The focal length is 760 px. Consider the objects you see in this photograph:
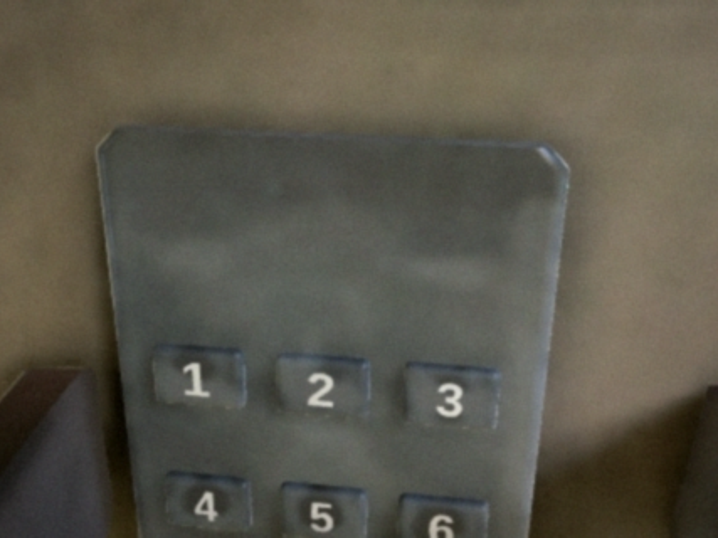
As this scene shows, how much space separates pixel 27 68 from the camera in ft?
0.23

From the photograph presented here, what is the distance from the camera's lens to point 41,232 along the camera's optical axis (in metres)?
0.08

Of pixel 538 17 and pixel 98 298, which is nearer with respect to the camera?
pixel 538 17

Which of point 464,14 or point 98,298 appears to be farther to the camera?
point 98,298

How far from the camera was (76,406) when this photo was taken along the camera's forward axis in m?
0.08

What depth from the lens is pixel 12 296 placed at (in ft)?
0.28

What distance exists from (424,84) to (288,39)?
0.041 ft

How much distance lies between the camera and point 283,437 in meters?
0.08

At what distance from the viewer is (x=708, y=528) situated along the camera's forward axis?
7.8 centimetres

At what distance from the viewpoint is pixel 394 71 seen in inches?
2.58

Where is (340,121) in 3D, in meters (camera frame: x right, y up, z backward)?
(-0.002, 0.013, -0.068)

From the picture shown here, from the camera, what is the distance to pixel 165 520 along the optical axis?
0.09 meters

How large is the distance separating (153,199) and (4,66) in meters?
0.02

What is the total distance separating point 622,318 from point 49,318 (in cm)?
6.1

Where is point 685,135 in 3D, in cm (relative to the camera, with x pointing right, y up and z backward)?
(2.8, 1.2, -6.5)
